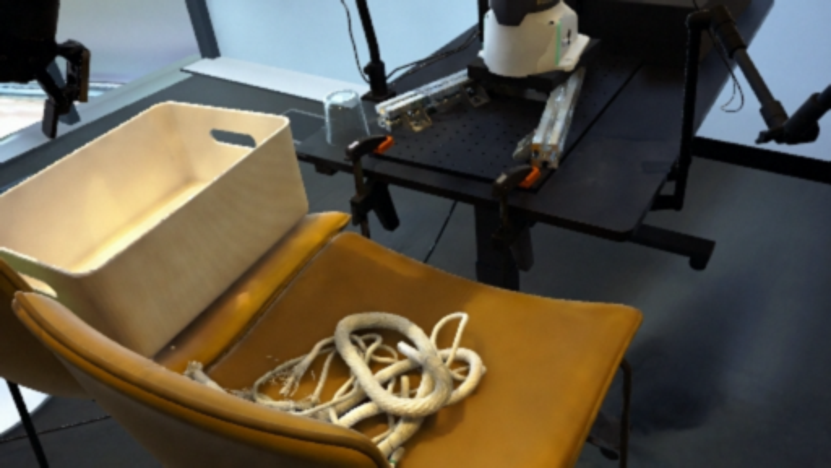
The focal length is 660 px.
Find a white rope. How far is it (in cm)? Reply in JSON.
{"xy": [455, 398], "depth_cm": 74.2}
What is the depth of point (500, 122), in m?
1.15
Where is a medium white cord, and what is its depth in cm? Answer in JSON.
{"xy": [255, 394], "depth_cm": 76.1}
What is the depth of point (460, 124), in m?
1.16
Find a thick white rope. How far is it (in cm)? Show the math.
Pixel: (435, 398)
Edges: (363, 388), (439, 357)
Size in the image = √((439 − 363)² + (388 − 357)²) = 82 px
Physical size ≈ 9.1 cm
Depth = focal length × physical size ÷ size in the image = 660 × 9.1 ÷ 82 = 73.2 cm
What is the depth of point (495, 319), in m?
0.85
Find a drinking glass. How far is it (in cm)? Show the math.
Pixel: (346, 121)
Edges: (324, 122), (363, 113)
Size in the image = √((363 − 324)² + (122 − 113)²) = 40 px
Physical size ≈ 6.9 cm
Depth = focal length × physical size ÷ size in the image = 660 × 6.9 ÷ 40 = 113.8 cm
